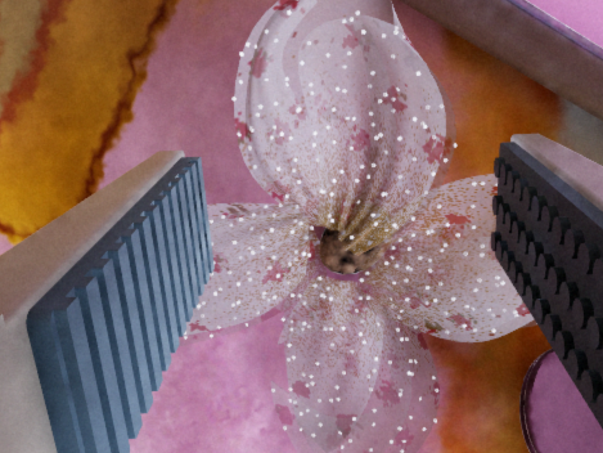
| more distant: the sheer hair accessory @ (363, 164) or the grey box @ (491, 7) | sheer hair accessory |
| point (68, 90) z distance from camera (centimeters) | 16 |
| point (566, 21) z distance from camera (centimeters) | 14 |
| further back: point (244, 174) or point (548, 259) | point (244, 174) |
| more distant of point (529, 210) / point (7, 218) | point (7, 218) |
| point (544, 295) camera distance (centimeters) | 8 |
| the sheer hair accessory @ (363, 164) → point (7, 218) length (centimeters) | 10 |
